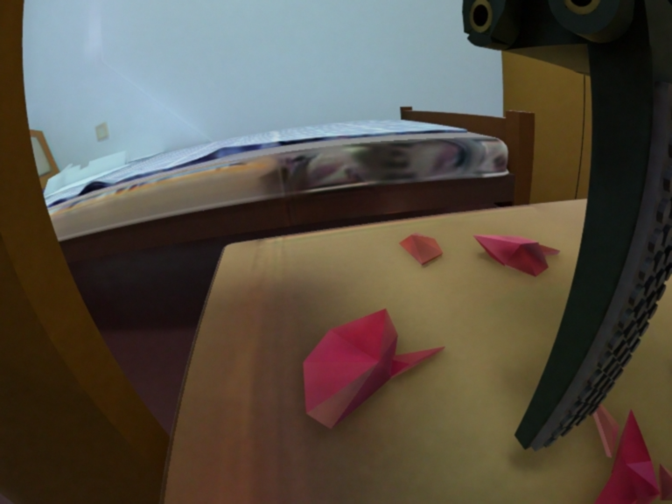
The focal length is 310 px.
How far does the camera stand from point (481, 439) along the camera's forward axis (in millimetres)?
63

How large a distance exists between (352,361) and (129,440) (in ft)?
0.266

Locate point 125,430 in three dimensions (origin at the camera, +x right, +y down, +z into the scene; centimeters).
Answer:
(-7.0, 5.9, 7.4)

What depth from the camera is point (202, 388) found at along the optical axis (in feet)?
0.283

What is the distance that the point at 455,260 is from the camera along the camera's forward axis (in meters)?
0.149

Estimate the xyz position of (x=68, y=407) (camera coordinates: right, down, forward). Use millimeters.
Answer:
(-85, 50, 64)

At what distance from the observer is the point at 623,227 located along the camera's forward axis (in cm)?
2.6

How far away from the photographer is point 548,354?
0.277ft

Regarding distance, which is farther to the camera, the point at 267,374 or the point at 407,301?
the point at 407,301

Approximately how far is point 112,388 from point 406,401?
9.2cm

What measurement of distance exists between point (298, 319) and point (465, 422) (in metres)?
0.071

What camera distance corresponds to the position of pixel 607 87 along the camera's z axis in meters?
0.023

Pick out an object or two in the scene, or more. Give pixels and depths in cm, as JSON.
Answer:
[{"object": "white papers", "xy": [101, 167], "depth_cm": 117.5}]

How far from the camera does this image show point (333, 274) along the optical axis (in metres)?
0.147

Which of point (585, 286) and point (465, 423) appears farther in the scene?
point (465, 423)

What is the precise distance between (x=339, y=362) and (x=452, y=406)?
35mm

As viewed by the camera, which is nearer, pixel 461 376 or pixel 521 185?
pixel 461 376

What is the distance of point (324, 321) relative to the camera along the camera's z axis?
115 millimetres
